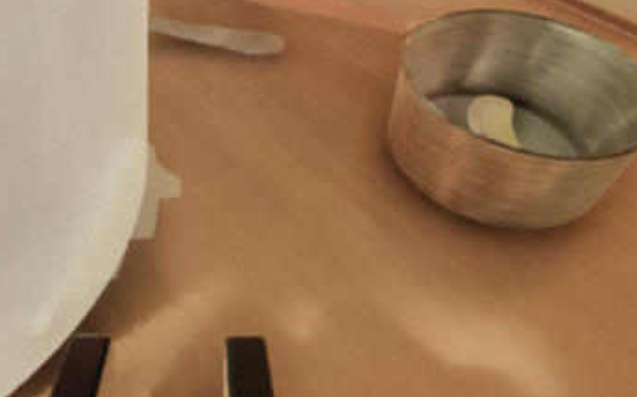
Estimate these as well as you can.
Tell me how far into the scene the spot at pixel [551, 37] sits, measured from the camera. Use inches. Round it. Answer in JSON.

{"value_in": 7}

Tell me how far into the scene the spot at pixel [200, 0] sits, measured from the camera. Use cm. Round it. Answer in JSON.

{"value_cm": 22}

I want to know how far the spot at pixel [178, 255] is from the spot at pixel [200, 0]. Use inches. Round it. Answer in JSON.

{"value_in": 5}

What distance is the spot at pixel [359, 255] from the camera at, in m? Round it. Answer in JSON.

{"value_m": 0.15}

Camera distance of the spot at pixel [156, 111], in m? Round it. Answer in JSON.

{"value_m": 0.18}

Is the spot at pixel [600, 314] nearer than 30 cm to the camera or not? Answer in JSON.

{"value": true}

